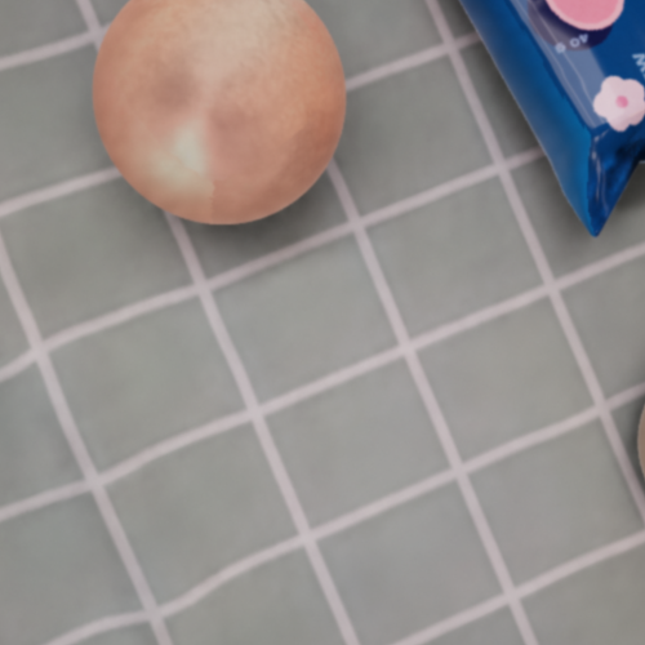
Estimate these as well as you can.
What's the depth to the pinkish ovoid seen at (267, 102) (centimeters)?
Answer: 20.8
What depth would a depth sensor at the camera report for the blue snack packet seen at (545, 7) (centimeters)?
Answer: 24.3
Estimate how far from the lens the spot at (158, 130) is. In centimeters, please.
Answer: 20.9
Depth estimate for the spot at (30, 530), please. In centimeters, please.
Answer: 25.1
